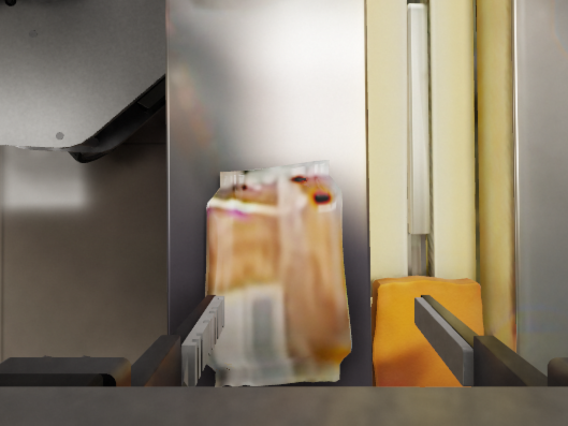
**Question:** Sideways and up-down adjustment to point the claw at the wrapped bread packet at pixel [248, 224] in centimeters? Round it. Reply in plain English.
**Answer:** Needs 3 centimeters to the left and 3 centimeters up to point at the wrapped bread packet.

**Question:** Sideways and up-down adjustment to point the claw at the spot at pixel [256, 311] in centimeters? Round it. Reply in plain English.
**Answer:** Needs 3 centimeters to the left and 1 centimeter down to point at the spot at pixel [256, 311].

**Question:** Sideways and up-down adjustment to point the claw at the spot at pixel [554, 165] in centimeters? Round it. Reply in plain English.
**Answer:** Needs 15 centimeters to the right and 6 centimeters up to point at the spot at pixel [554, 165].

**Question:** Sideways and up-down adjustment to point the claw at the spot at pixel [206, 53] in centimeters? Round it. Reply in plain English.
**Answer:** Needs 6 centimeters to the left and 12 centimeters up to point at the spot at pixel [206, 53].

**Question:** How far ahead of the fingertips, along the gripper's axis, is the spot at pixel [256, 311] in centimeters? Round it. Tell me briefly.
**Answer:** Roughly 3 centimeters ahead of the tips.

